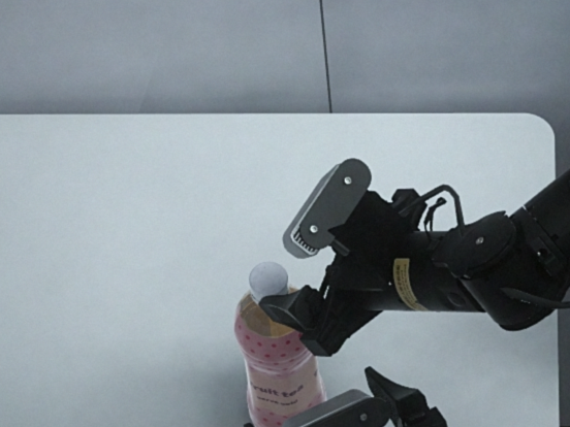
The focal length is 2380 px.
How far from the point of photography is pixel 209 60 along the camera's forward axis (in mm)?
2131

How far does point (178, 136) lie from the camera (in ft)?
7.11

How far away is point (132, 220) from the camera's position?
2122 millimetres

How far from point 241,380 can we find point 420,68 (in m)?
0.34

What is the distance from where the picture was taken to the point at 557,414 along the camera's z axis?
198.8 centimetres

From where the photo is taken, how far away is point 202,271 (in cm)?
208.8

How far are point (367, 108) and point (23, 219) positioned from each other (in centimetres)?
33.2

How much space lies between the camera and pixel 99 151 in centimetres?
216.5

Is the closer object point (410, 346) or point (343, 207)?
point (343, 207)

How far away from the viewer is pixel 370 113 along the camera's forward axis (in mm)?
2164

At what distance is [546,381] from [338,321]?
35.2 centimetres

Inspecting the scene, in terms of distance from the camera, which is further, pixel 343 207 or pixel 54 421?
pixel 54 421

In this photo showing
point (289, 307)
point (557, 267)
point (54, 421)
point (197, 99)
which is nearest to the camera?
point (557, 267)

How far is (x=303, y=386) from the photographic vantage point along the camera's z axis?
191.8cm

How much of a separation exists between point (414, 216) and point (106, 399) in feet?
1.29

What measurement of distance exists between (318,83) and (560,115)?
22.9cm

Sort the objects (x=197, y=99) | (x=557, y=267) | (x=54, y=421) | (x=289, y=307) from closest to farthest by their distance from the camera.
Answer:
(x=557, y=267) < (x=289, y=307) < (x=54, y=421) < (x=197, y=99)

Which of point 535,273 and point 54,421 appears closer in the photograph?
point 535,273

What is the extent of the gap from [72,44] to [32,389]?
1.018ft

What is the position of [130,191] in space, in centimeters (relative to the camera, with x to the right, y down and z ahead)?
(-13.8, -2.0, 213.9)

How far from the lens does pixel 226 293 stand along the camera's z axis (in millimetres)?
2074

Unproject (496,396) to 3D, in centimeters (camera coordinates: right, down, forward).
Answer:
(17.7, 15.4, 200.1)

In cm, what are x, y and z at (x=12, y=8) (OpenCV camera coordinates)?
(-23.6, -17.8, 206.9)
